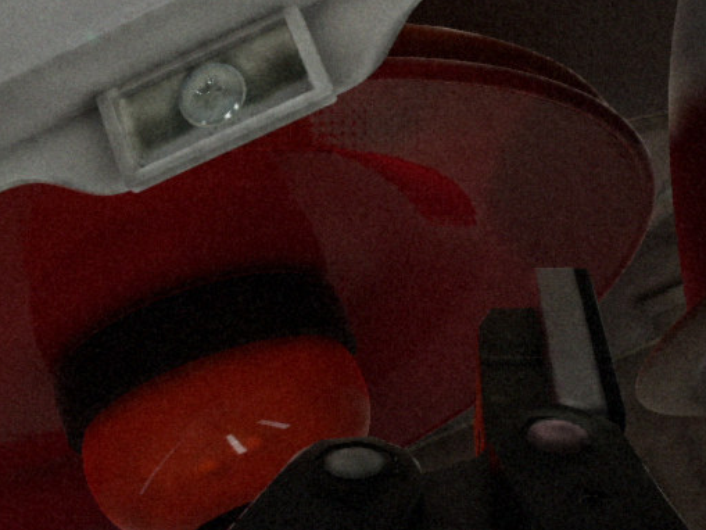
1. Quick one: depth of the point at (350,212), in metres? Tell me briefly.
The range from the camera to the point at (350,212) is 0.278 metres.
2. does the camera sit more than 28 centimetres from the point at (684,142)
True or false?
False.
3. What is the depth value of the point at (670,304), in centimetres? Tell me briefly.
In this image, the depth of the point at (670,304) is roughly 39.6 centimetres.
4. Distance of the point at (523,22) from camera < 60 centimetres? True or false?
True.
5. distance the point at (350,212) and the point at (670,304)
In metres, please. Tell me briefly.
The estimated distance from the point at (670,304) to the point at (350,212) is 0.151 metres.
